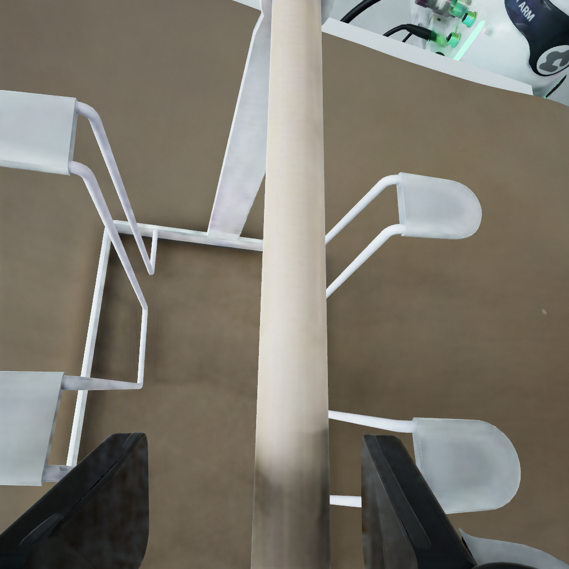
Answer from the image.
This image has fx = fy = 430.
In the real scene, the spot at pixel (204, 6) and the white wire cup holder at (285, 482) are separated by 371 mm, point to point.
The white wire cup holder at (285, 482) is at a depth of 69 mm.
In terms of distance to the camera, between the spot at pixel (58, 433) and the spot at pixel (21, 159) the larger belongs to the spot at pixel (58, 433).
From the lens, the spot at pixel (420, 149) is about 349 mm away.
